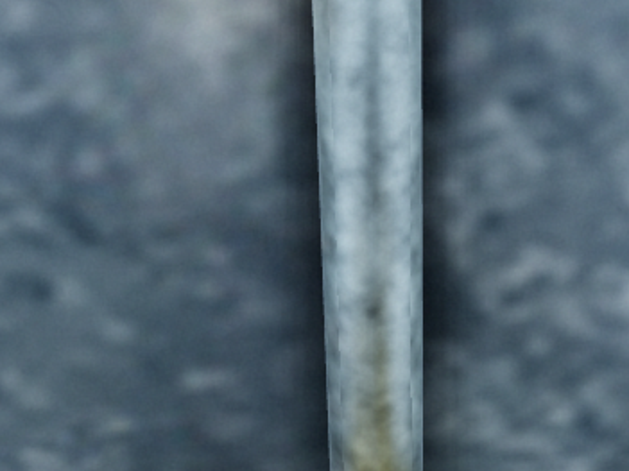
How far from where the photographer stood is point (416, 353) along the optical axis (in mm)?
72

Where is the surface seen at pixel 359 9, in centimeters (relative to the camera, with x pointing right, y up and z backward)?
(0.3, 1.5, -6.2)

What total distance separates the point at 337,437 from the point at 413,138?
0.081 ft

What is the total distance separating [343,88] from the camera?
2.51 inches

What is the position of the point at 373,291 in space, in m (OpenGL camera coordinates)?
(0.004, -0.004, -0.068)

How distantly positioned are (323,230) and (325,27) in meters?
0.015

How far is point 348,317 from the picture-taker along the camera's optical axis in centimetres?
6.9

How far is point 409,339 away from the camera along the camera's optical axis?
2.77 inches

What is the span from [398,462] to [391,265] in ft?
0.054

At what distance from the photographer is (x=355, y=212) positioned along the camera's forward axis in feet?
0.218

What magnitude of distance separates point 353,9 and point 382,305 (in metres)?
0.021

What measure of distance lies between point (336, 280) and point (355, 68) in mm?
16

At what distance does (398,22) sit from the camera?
0.204 feet

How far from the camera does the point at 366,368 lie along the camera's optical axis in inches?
2.76

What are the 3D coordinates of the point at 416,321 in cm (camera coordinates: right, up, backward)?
(0.8, -0.7, -7.1)

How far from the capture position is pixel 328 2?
6.2 cm

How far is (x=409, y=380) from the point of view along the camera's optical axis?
7.1cm

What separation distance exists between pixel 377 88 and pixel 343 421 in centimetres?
2.6
